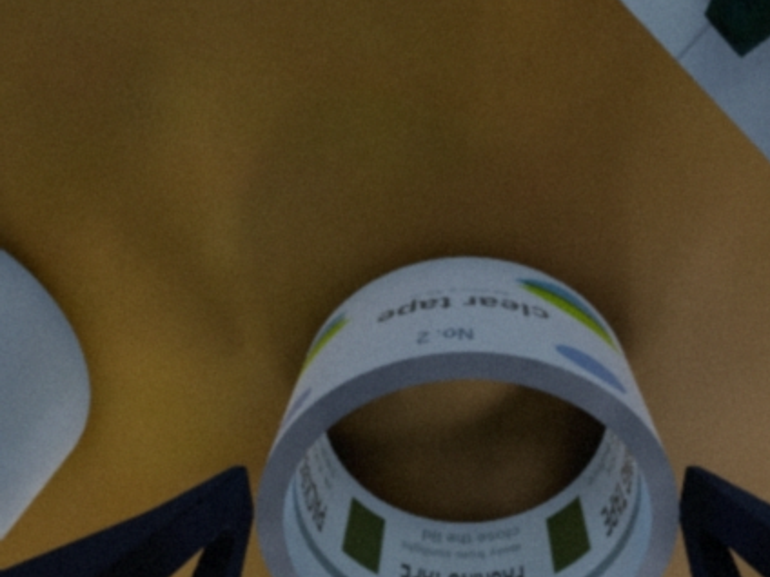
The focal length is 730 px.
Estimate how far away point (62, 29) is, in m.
0.146
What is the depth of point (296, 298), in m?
0.176
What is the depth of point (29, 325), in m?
0.165
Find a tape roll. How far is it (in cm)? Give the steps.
Pixel: (411, 325)
Edge pixels: (283, 420), (678, 514)
Apparent span = sqrt((678 - 283)^2 + (514 - 420)^2) = 406 px
Actual span ≈ 8.1 cm
Distance = focal length * actual span / apparent span = 730 * 8.1 / 406 = 14.6 cm
